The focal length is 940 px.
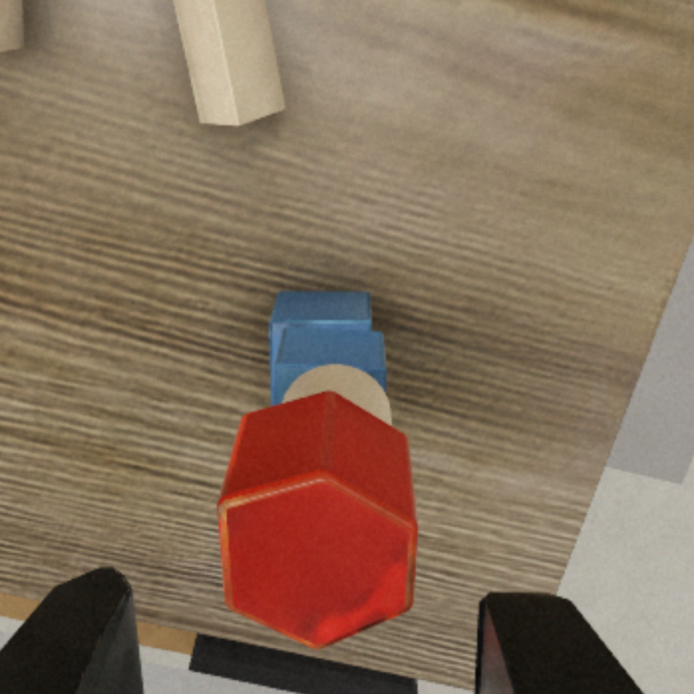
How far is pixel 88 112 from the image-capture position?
279mm

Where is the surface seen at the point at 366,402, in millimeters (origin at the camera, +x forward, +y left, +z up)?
(225, -5, -13)

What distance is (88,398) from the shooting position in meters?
0.312

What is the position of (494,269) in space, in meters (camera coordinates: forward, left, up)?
(0.294, -0.046, 0.024)

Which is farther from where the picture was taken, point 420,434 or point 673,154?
point 420,434

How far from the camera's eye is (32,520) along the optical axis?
1.076ft

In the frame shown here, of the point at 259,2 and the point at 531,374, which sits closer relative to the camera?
the point at 259,2

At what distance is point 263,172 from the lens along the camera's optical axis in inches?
11.20

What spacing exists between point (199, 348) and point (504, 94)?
4.87 inches

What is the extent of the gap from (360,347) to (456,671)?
15.4cm

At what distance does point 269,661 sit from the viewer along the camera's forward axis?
0.654 m

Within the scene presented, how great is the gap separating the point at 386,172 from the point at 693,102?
0.093 m

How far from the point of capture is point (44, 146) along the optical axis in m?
0.283

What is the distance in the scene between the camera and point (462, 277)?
29.5cm

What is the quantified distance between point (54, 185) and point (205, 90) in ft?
0.189

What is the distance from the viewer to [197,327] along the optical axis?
0.992ft

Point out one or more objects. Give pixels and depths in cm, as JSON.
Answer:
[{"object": "wooden triangular prism", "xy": [213, 26], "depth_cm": 25.0}, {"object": "blue cube", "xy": [358, 354], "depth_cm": 25.2}, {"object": "red hexagonal block", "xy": [335, 533], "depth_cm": 17.9}]

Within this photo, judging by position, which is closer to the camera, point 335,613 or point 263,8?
point 335,613
